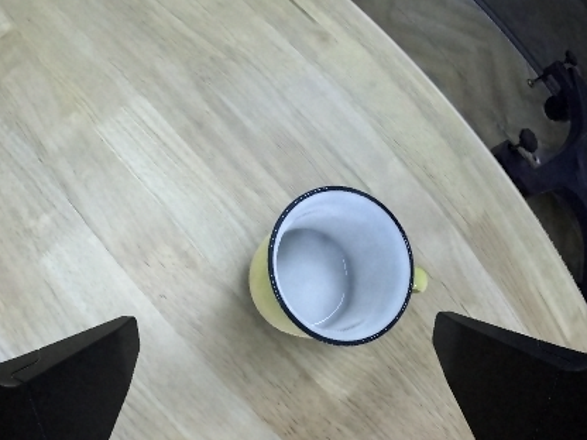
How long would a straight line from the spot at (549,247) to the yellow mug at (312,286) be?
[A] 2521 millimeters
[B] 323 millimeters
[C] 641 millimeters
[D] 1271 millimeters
B
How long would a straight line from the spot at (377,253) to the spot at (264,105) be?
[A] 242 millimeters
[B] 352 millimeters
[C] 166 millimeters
C
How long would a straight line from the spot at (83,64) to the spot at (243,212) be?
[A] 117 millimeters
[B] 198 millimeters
B
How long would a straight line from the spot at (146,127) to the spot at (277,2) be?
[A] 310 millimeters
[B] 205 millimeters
B
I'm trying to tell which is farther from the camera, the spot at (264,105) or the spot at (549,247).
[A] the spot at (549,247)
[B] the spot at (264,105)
A
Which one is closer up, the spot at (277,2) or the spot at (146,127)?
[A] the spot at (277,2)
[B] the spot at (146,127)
B
